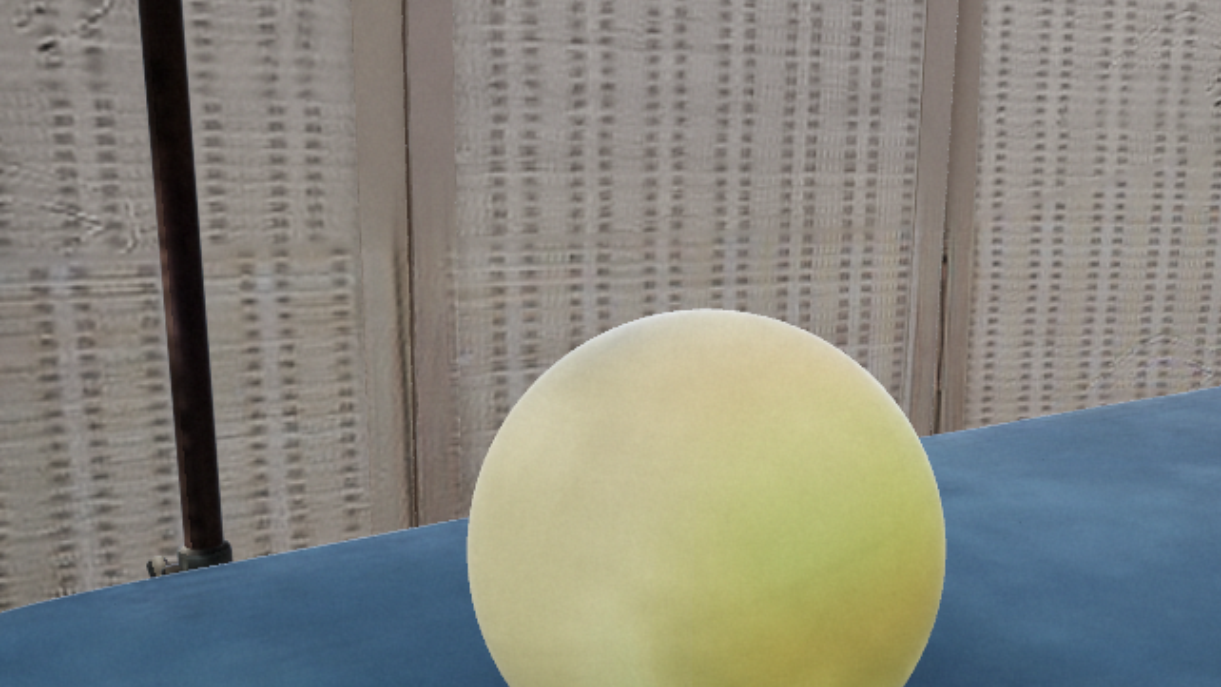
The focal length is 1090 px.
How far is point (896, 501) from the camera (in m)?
0.125
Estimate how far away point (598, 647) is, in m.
0.118
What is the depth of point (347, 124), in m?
0.782
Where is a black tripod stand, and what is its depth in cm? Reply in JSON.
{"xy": [170, 172], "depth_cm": 50.8}
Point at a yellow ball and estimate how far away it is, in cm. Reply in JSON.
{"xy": [685, 507], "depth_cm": 11.6}
